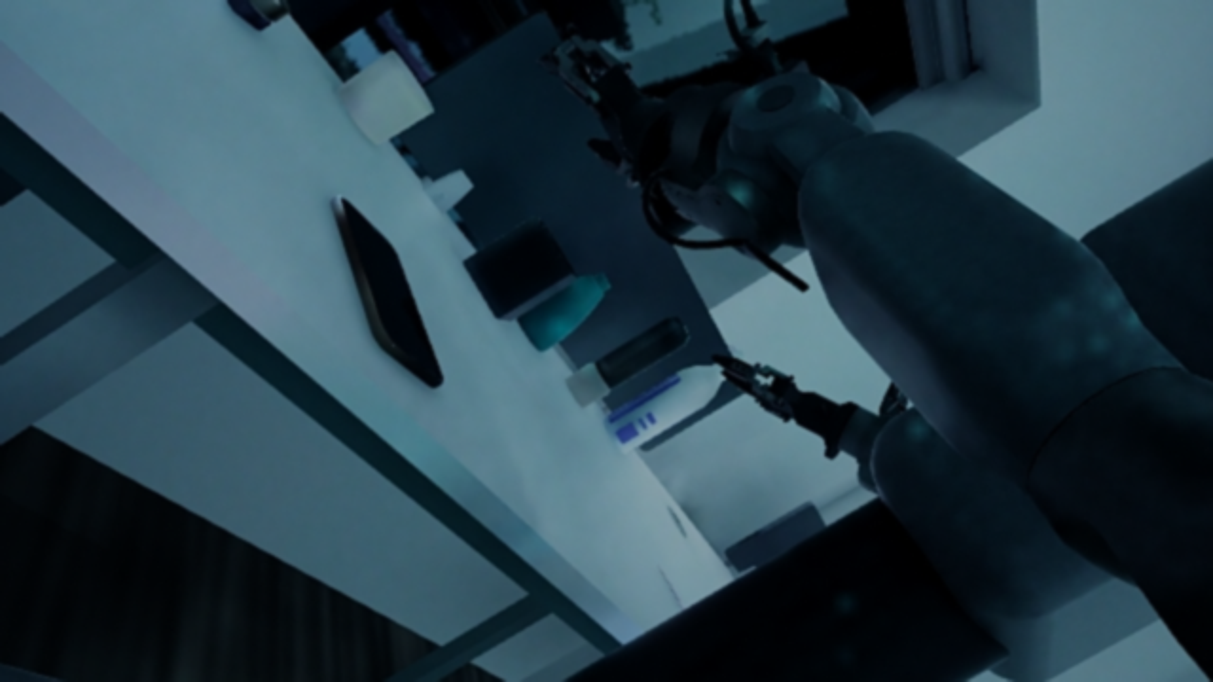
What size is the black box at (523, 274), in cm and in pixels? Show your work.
Real size ≈ 10.4 cm
Opposite edges: (499, 236), (540, 302)
Size in the image = sqrt((540 - 499)^2 + (302 - 236)^2) = 78 px
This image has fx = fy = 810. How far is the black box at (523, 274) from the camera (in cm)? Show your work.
Depth = focal length * real size / size in the image = 810 * 10.4 / 78 = 108.0 cm
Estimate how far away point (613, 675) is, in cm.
56.2
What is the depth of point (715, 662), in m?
0.531
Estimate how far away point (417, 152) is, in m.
1.032
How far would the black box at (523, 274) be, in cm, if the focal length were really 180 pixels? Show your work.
Depth = focal length * real size / size in the image = 180 * 10.4 / 78 = 24.0 cm
